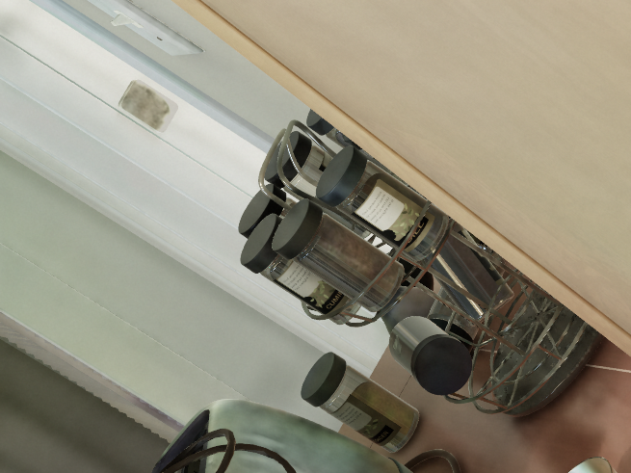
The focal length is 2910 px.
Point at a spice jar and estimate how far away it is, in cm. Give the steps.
Position in the image: (336, 383)
Edges: (310, 370), (410, 437)
Apparent size = sqrt((410 - 310)^2 + (437 - 370)^2) = 120 px
True size: about 9.4 cm
Depth = focal length * true size / apparent size = 2910 * 9.4 / 120 = 227.9 cm
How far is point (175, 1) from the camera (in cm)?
186.5
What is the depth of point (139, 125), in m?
3.269
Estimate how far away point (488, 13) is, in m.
1.490
